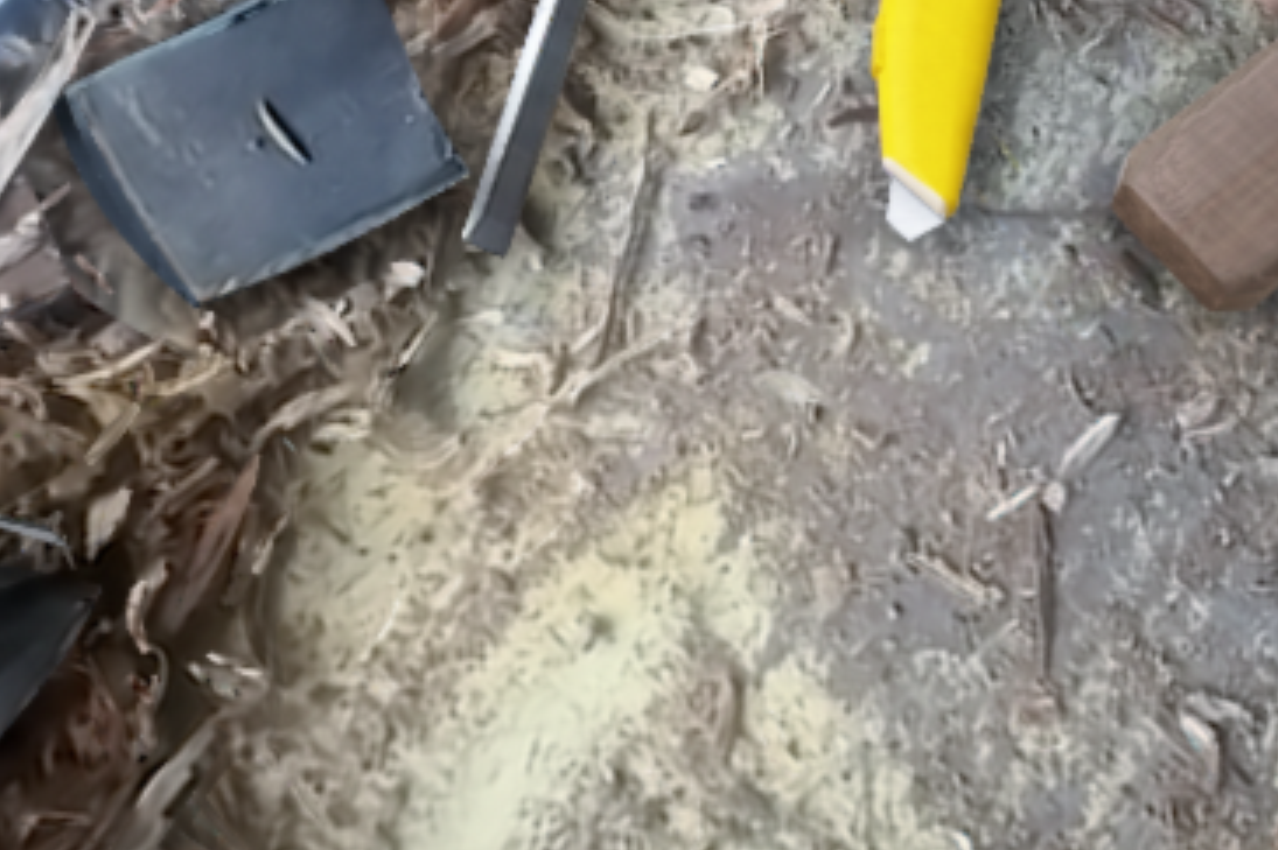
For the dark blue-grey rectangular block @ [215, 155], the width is 0.08 m.
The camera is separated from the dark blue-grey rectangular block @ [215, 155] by 0.57 m.
